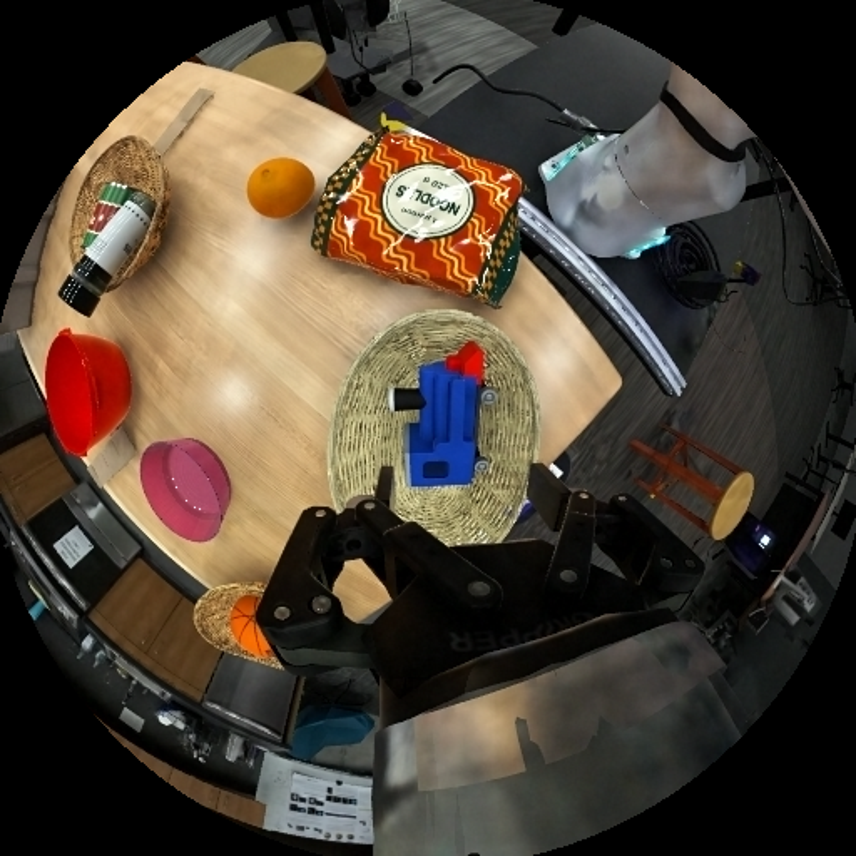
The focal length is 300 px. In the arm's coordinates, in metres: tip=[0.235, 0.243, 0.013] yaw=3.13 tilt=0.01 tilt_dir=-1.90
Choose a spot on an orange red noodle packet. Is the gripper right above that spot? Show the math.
Orange red noodle packet: pixel (375, 194)
Going straight down, the gripper lands at: (450, 443)
Error right in the image ≈ -0.058 m
Error up in the image ≈ 0.187 m
Image right, in the arm's axes = (cos(yaw), sin(yaw)) = (cos(3.13), sin(3.13)) = (-1.000, 0.012)
Image up, in the arm's axes = (-sin(yaw), cos(yaw)) = (-0.012, -1.000)
Move = error right * image right + error up * image up = -0.058 * (-1.000, 0.012) + 0.187 * (-0.012, -1.000) = (0.056, -0.188) m
Target = tip + move = (0.235, 0.243) + (0.056, -0.188) = (0.291, 0.055) m
Length of the move = sqrt(0.056^2 + (-0.188)^2) = 0.196 m
Lined up (within 0.02 m)? 0.196 >= 0.02, so no
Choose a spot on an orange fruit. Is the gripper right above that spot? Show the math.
Orange fruit: pixel (278, 191)
Going straight down, the gripper lands at: (450, 443)
Error right in the image ≈ -0.133 m
Error up in the image ≈ 0.195 m
Image right, in the arm's axes = (cos(yaw), sin(yaw)) = (cos(3.13), sin(3.13)) = (-1.000, 0.012)
Image up, in the arm's axes = (-sin(yaw), cos(yaw)) = (-0.012, -1.000)
Move = error right * image right + error up * image up = -0.133 * (-1.000, 0.012) + 0.195 * (-0.012, -1.000) = (0.131, -0.197) m
Target = tip + move = (0.235, 0.243) + (0.131, -0.197) = (0.366, 0.046) m
Length of the move = sqrt(0.131^2 + (-0.197)^2) = 0.237 m
Lined up (within 0.02 m)? 0.237 >= 0.02, so no
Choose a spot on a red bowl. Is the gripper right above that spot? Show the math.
Red bowl: pixel (104, 403)
Going straight down, the gripper lands at: (450, 443)
Error right in the image ≈ -0.351 m
Error up in the image ≈ 0.037 m
Image right, in the arm's axes = (cos(yaw), sin(yaw)) = (cos(3.13), sin(3.13)) = (-1.000, 0.012)
Image up, in the arm's axes = (-sin(yaw), cos(yaw)) = (-0.012, -1.000)
Move = error right * image right + error up * image up = -0.351 * (-1.000, 0.012) + 0.037 * (-0.012, -1.000) = (0.351, -0.041) m
Target = tip + move = (0.235, 0.243) + (0.351, -0.041) = (0.586, 0.202) m
Length of the move = sqrt(0.351^2 + (-0.041)^2) = 0.353 m
Lined up (within 0.02 m)? 0.353 >= 0.02, so no
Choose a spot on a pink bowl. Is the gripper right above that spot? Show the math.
Pink bowl: pixel (179, 484)
Going straight down, the gripper lands at: (450, 443)
Error right in the image ≈ -0.310 m
Error up in the image ≈ -0.078 m
Image right, in the arm's axes = (cos(yaw), sin(yaw)) = (cos(3.13), sin(3.13)) = (-1.000, 0.012)
Image up, in the arm's axes = (-sin(yaw), cos(yaw)) = (-0.012, -1.000)
Move = error right * image right + error up * image up = -0.310 * (-1.000, 0.012) + (-0.078) * (-0.012, -1.000) = (0.311, 0.074) m
Target = tip + move = (0.235, 0.243) + (0.311, 0.074) = (0.546, 0.317) m
Length of the move = sqrt(0.311^2 + 0.074^2) = 0.320 m
Lined up (within 0.02 m)? 0.320 >= 0.02, so no
